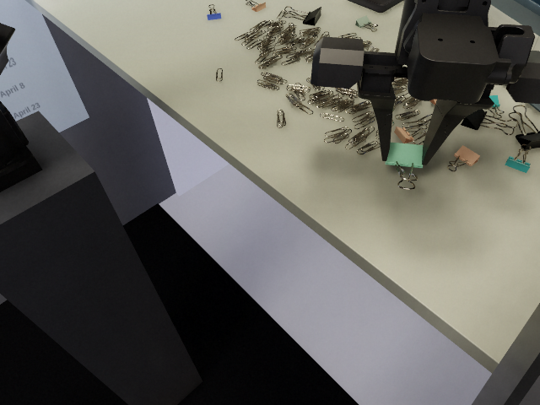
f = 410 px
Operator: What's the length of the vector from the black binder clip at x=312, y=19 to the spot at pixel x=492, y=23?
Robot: 24.3 cm
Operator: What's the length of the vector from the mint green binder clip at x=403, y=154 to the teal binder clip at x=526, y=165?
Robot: 12.5 cm
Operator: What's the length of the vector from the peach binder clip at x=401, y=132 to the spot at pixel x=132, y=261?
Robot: 37.4 cm
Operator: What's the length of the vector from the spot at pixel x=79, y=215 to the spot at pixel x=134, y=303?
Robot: 21.2 cm
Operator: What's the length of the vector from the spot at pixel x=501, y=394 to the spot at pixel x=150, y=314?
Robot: 61.4 cm
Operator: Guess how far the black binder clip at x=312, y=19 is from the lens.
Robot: 60.7 cm
